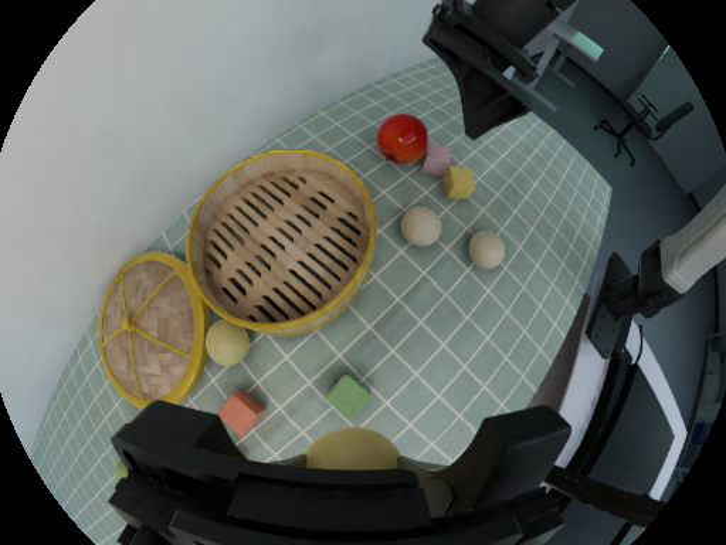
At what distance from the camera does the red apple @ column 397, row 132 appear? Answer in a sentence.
The z-distance from the camera to the red apple @ column 397, row 132 is 30.3 cm.
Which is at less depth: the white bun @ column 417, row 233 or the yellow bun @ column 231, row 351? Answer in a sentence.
Between the white bun @ column 417, row 233 and the yellow bun @ column 231, row 351, the one more in the foreground is the yellow bun.
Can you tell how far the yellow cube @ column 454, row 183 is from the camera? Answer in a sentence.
The camera's distance to the yellow cube @ column 454, row 183 comes out to 32.4 cm.
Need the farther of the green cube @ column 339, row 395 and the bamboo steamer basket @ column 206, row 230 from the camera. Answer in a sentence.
Of the green cube @ column 339, row 395 and the bamboo steamer basket @ column 206, row 230, the one farther from the camera is the bamboo steamer basket.
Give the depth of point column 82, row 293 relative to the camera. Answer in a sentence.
From the lens, point column 82, row 293 is about 23.1 cm away.
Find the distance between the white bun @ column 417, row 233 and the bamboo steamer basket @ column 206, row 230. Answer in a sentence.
Measured point to point, the white bun @ column 417, row 233 and the bamboo steamer basket @ column 206, row 230 are 26.6 cm apart.
